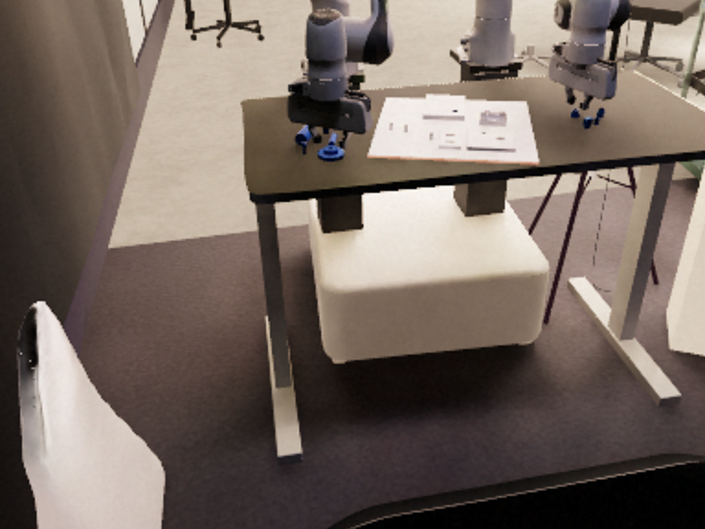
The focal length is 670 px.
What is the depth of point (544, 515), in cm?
166.6
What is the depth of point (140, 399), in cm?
204.8
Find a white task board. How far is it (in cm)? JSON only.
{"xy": [485, 140], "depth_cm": 156.5}
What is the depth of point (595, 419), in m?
1.93
